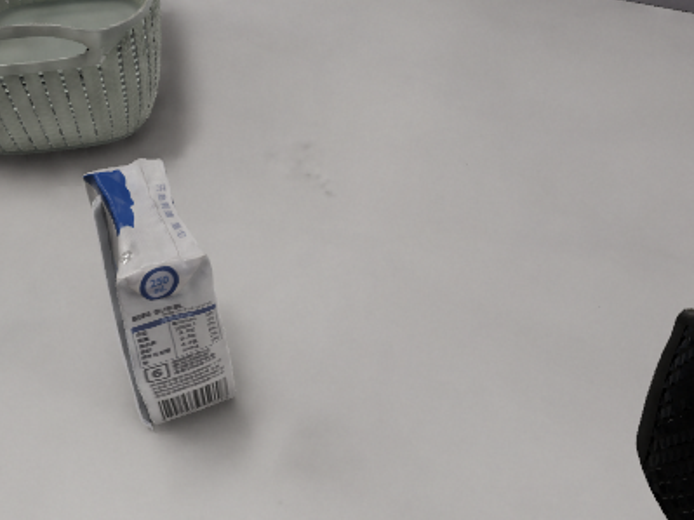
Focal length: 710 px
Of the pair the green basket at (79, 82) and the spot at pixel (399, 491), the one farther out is the green basket at (79, 82).
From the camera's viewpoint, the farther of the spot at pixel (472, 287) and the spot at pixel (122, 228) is the spot at pixel (472, 287).
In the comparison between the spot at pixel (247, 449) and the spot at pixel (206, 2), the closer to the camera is the spot at pixel (247, 449).
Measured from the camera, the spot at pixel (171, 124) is 47.1 cm away.
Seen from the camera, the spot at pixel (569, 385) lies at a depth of 36.3 cm.
